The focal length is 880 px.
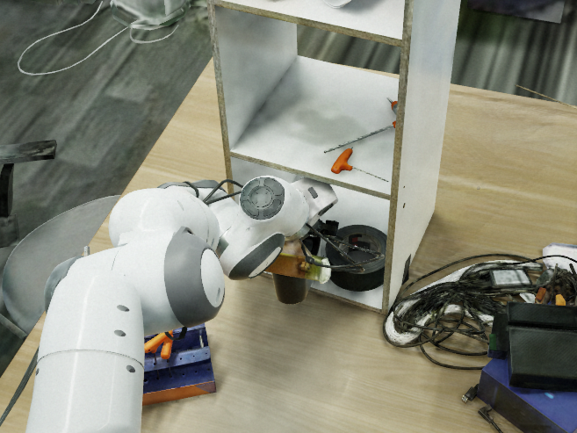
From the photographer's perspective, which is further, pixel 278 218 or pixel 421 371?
pixel 421 371

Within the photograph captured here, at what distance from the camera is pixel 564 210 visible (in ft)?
5.956

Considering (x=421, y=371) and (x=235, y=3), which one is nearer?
(x=235, y=3)

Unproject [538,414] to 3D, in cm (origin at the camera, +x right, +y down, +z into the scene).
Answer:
(39.8, 31.4, 140.8)

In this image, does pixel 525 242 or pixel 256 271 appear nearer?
pixel 256 271

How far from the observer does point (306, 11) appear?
49.39 inches

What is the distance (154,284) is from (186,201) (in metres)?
0.177

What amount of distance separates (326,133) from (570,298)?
0.544 meters

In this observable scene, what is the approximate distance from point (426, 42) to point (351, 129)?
0.275 metres

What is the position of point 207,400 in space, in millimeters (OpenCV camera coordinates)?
(-139, 318, 1530)

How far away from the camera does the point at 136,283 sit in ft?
3.268

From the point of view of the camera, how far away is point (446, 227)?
5.884 ft

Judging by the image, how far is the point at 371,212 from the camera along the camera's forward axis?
5.923ft

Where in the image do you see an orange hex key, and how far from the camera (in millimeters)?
(341,165), 1456 millimeters

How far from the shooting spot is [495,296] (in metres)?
1.663

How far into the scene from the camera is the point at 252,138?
4.999 ft

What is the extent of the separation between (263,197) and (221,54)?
230 mm

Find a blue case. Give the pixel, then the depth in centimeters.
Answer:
(570, 419), 139.3 centimeters

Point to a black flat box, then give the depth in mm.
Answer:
[558,328], 1479 mm

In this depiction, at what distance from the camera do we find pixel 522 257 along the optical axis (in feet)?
5.649
